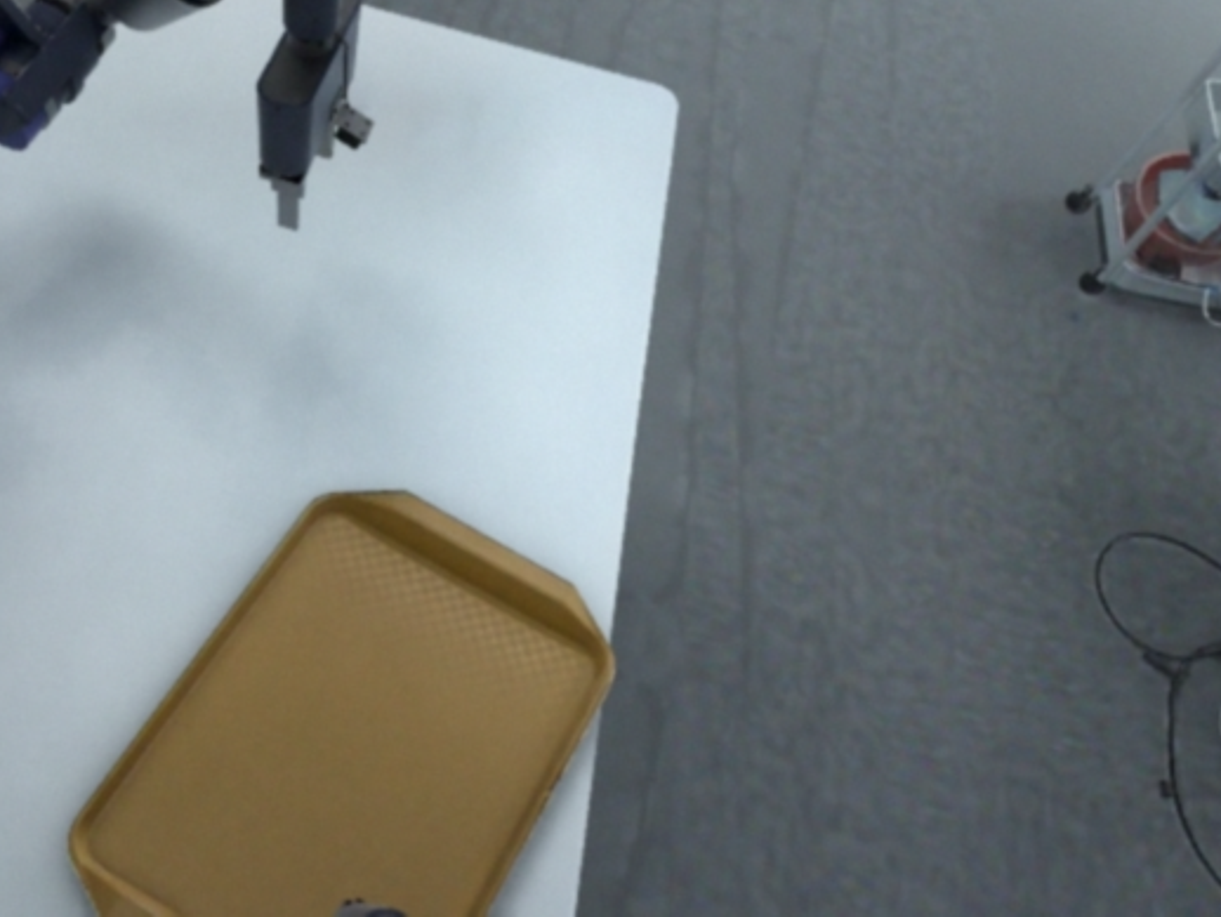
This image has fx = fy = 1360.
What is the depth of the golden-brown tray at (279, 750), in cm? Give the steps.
Physical size ~ 31.2 cm
Edge pixels: (189, 667), (520, 853)
Size in pixels = sqrt((520 - 189)**2 + (853 - 667)**2) = 380 px
Depth = focal length * physical size / size in pixels = 1360 * 31.2 / 380 = 111.7 cm
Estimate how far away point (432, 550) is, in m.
1.212
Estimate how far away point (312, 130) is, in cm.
113.7
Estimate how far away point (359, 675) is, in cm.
115.3
